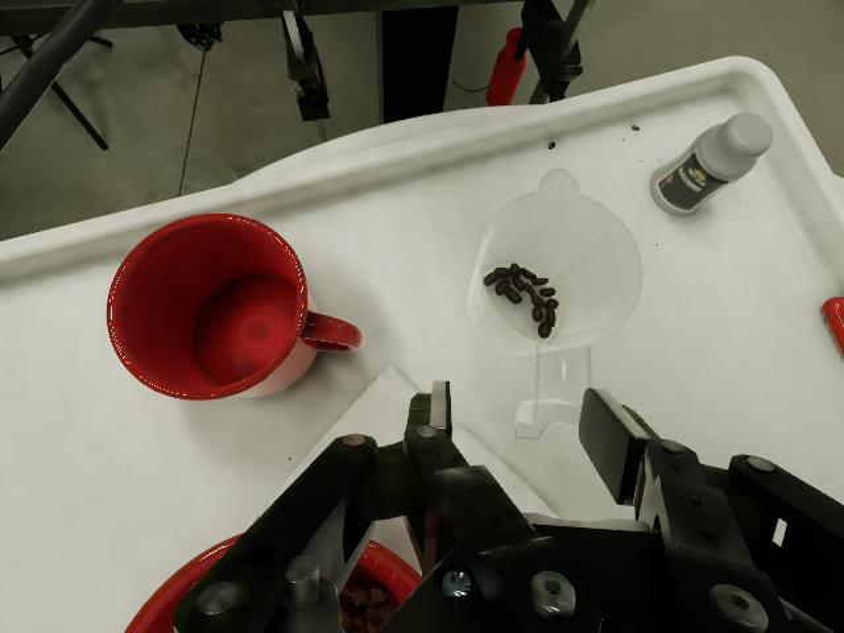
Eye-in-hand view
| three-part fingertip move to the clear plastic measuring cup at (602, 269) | right: 6.4 centimetres; up: 3.9 centimetres; forward: 9.9 centimetres |
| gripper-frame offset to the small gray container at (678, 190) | right: 13.6 centimetres; up: 8.4 centimetres; forward: 17.0 centimetres |
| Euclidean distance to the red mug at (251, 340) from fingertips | 18.4 centimetres |
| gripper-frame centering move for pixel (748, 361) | right: 18.4 centimetres; down: 3.0 centimetres |
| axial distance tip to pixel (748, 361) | 14.1 centimetres |
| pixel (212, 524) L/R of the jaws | left |
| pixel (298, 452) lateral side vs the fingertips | left |
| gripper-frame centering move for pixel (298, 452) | left: 11.2 centimetres; down: 7.2 centimetres |
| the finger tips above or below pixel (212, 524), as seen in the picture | above |
